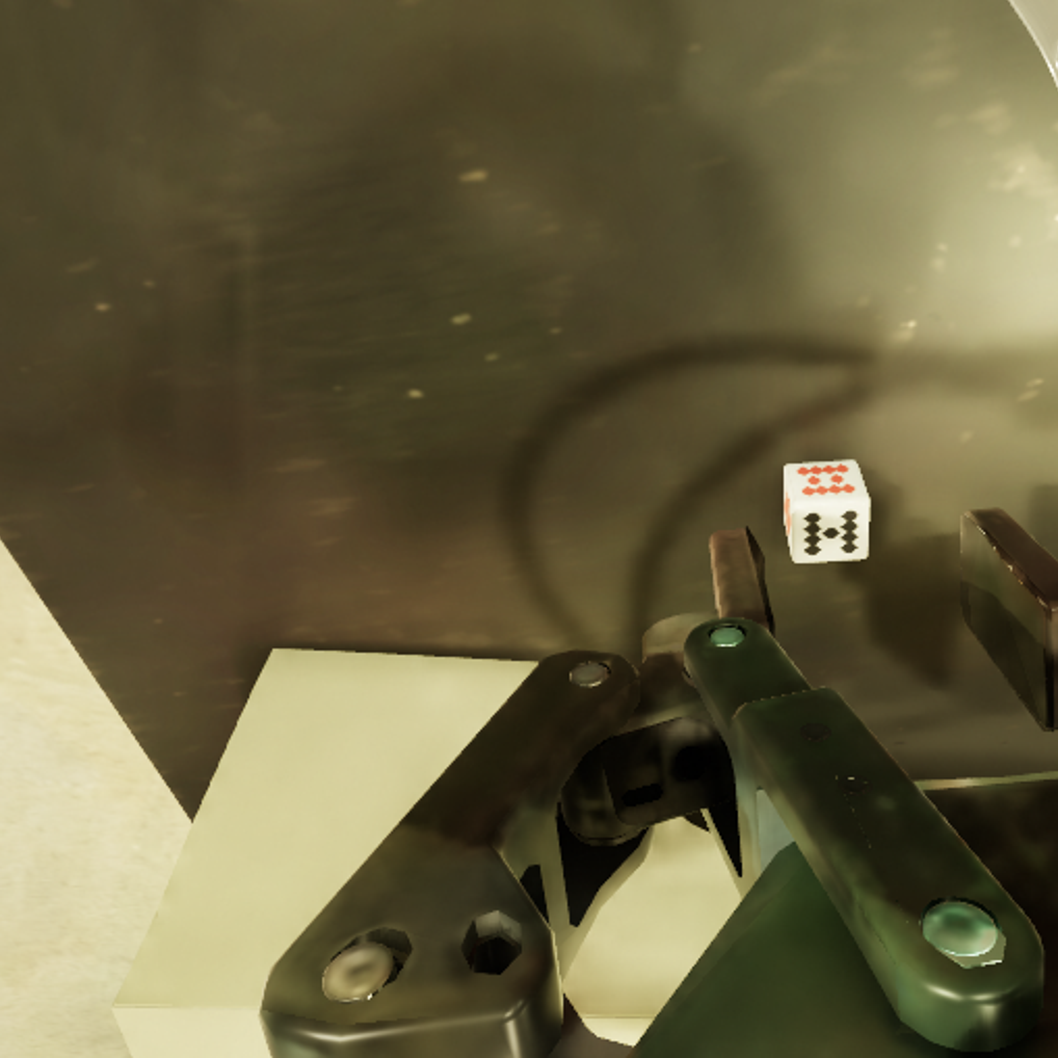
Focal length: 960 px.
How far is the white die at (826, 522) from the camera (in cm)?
20.4
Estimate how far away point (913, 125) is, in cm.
16.9
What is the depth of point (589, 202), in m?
0.175
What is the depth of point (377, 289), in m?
0.183
